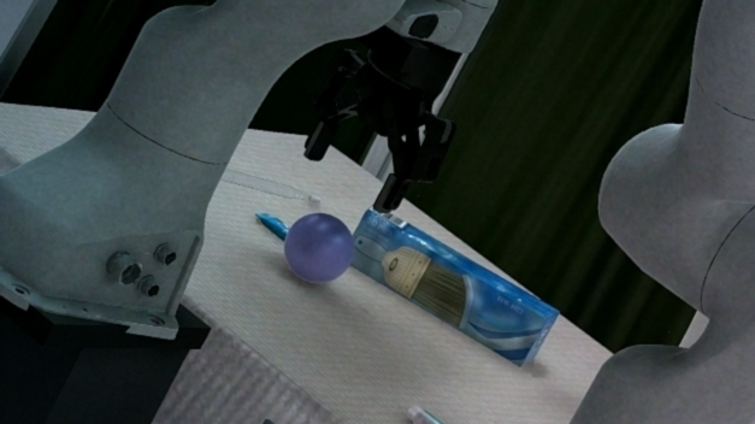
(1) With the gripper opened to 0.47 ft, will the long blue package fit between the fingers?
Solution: yes
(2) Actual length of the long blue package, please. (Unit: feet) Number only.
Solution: 0.7
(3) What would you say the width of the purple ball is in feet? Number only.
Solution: 0.2
